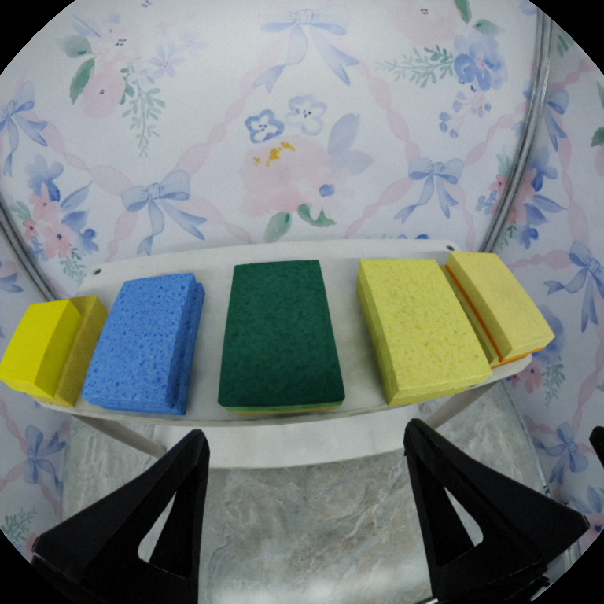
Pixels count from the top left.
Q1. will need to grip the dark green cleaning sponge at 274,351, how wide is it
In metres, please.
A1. 0.068 m

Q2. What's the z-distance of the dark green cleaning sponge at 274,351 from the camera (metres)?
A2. 0.151 m

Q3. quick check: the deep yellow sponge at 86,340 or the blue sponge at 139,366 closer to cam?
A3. the blue sponge

